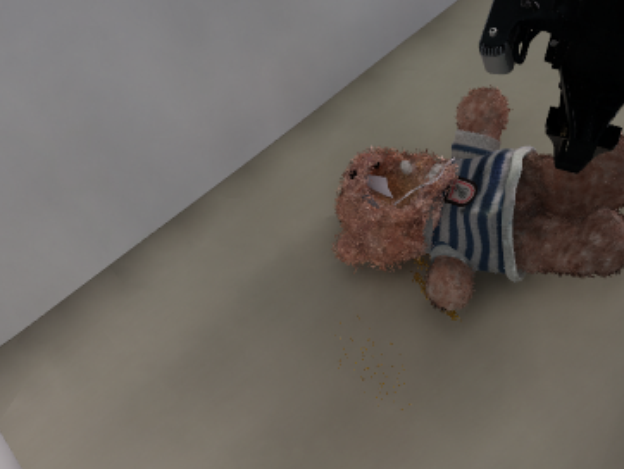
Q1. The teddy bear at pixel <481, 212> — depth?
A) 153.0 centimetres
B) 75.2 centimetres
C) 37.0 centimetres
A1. B) 75.2 centimetres

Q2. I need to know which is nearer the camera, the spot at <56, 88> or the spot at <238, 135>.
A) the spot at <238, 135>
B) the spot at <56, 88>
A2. B) the spot at <56, 88>

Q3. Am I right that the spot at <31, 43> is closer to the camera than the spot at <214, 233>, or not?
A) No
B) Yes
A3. B) Yes

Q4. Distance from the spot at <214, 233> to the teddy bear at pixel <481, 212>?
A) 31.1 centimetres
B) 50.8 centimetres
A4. A) 31.1 centimetres

